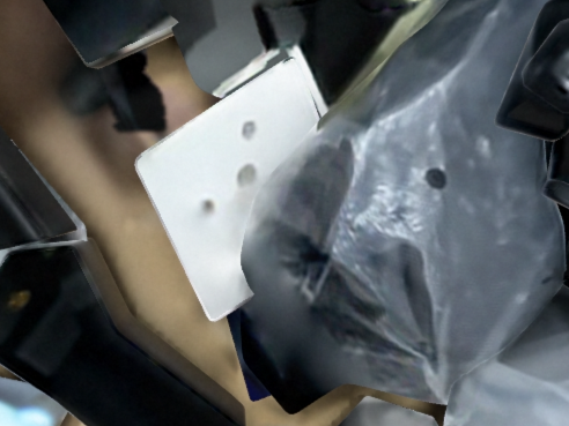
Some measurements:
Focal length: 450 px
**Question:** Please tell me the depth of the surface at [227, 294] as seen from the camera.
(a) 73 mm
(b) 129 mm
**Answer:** (b)

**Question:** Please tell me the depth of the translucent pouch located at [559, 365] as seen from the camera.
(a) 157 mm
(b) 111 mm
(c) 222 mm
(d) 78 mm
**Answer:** (b)

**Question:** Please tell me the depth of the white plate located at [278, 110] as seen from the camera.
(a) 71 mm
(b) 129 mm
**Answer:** (b)

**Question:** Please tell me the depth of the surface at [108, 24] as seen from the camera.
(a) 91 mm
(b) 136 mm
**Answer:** (b)

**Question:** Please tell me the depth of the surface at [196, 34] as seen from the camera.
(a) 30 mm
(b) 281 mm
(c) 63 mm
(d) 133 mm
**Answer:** (d)

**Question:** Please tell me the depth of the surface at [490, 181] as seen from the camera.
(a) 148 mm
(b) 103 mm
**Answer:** (b)

